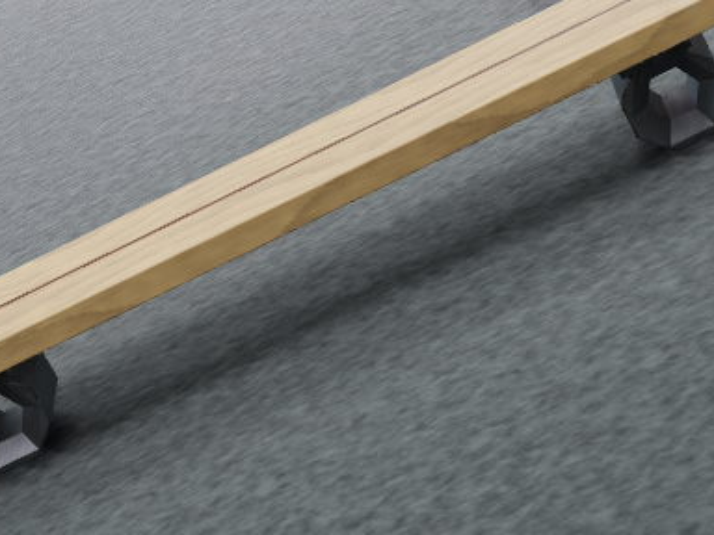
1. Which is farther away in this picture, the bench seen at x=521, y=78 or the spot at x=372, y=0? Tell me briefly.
It would be the spot at x=372, y=0.
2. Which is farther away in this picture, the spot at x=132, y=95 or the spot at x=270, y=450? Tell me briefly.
It would be the spot at x=132, y=95.
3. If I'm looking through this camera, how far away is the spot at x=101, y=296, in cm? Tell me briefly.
It's 47.5cm away.
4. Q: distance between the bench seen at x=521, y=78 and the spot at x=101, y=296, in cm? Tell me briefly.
Best guess: 7.3cm.
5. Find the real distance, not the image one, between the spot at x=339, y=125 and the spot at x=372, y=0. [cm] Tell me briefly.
Approximately 14.6cm.
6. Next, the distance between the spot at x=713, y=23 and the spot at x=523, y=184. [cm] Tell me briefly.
5.0cm
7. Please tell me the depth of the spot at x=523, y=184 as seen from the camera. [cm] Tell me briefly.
Close to 49.7cm.
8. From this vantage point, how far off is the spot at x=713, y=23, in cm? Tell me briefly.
The spot at x=713, y=23 sits about 46.2cm away.
